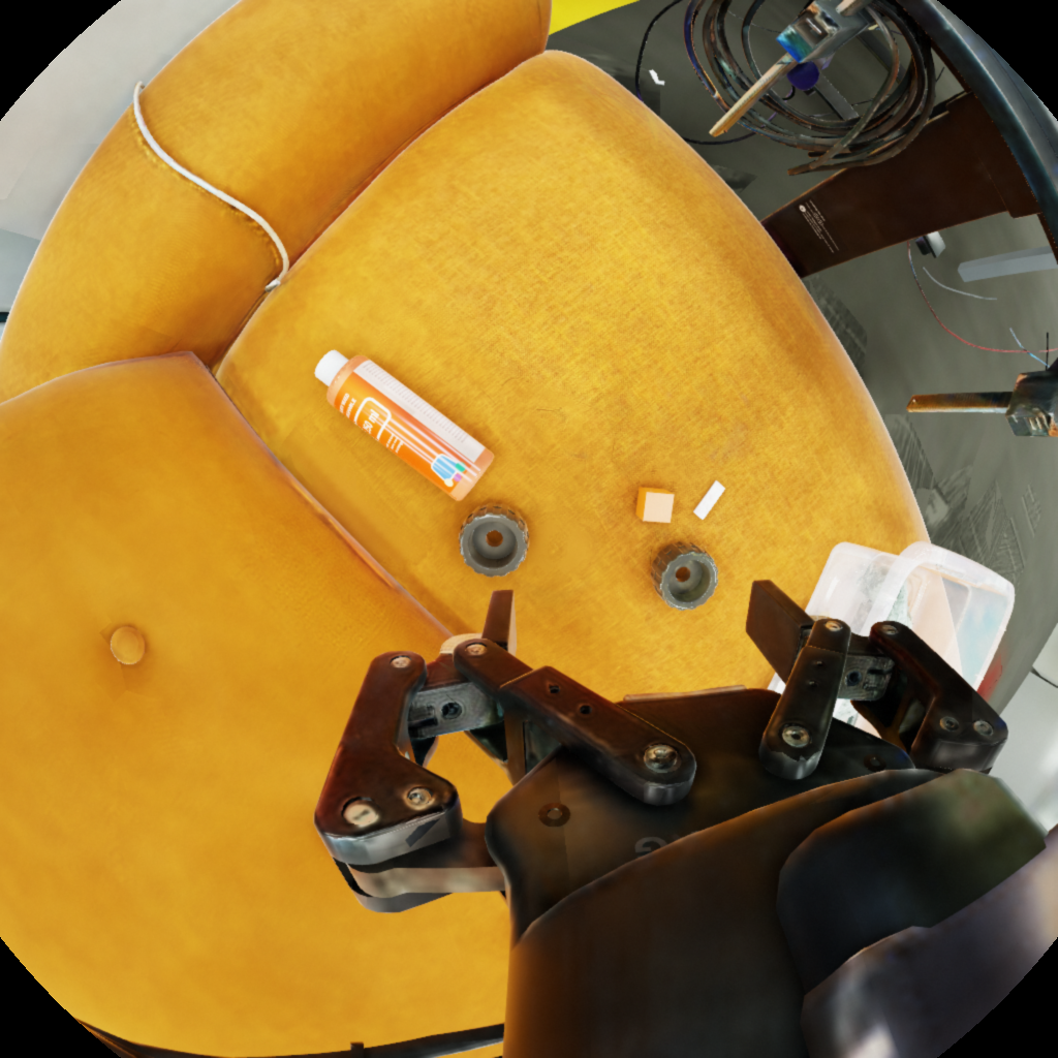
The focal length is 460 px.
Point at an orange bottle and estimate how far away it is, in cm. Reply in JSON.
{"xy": [435, 442], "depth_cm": 34.1}
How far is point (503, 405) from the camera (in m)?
0.381
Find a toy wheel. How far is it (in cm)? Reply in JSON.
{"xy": [477, 523], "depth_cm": 37.7}
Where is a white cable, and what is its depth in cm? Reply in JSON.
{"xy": [224, 195], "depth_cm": 22.9}
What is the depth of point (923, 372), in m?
0.833
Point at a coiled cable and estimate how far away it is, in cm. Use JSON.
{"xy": [818, 161], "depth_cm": 21.3}
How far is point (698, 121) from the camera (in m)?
0.671
